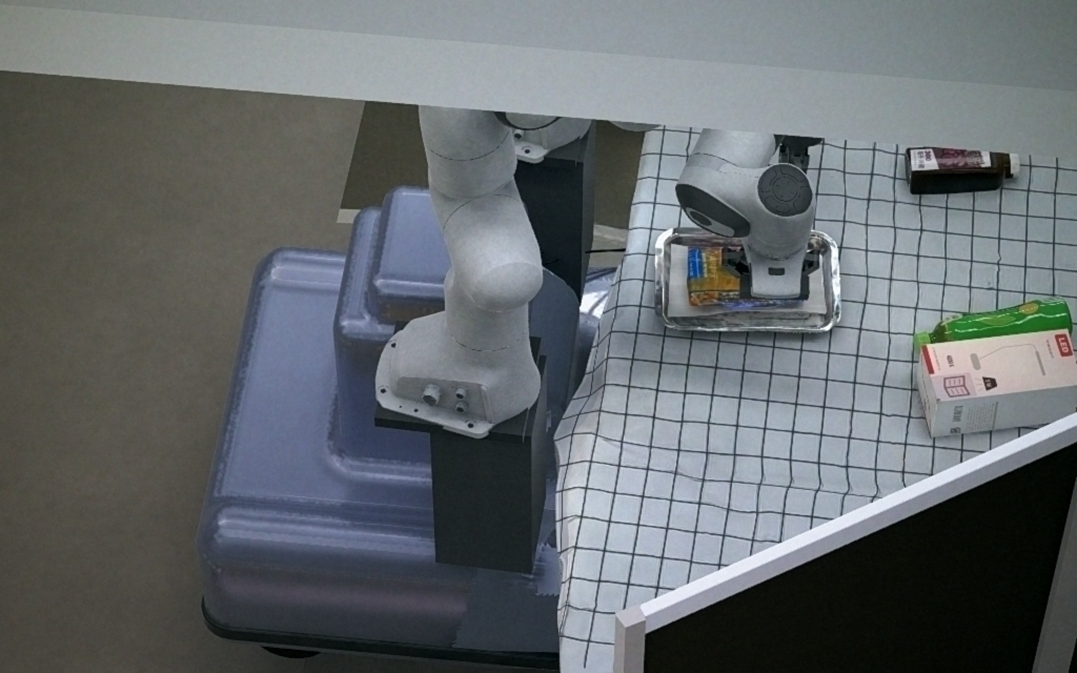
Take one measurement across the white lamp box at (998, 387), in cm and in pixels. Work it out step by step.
True span ≈ 12.4 cm
Endpoints: (992, 337), (1003, 428)
Apparent span = √((1003 - 992)² + (428 - 337)²) = 92 px
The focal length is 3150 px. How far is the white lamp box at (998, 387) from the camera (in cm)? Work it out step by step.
Distance from the camera = focal length × true span / apparent span = 3150 × 12.4 / 92 = 424.6 cm
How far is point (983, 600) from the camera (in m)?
3.173
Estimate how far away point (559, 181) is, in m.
4.603
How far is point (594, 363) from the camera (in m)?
4.376
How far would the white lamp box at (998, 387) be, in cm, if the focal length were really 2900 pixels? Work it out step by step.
Distance from the camera = focal length × true span / apparent span = 2900 × 12.4 / 92 = 390.9 cm
